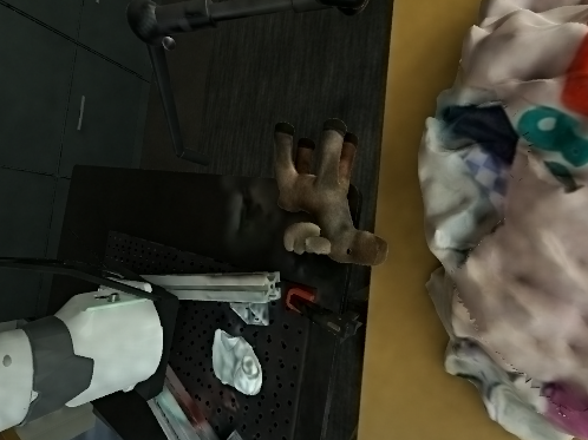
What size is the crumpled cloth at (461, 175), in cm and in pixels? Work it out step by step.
True size: about 13.4 cm
Opposite edges: (428, 245), (497, 100)
Apparent size = sqrt((497 - 428)^2 + (245 - 100)^2) = 161 px
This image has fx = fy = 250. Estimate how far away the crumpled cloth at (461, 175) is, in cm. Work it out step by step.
Distance = focal length * true size / apparent size = 250 * 13.4 / 161 = 20.8 cm
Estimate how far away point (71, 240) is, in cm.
77.2
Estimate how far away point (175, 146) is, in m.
0.423
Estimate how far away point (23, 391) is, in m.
0.279
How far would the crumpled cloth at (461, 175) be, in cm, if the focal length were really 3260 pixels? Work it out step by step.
Distance = focal length * true size / apparent size = 3260 * 13.4 / 161 = 271.3 cm
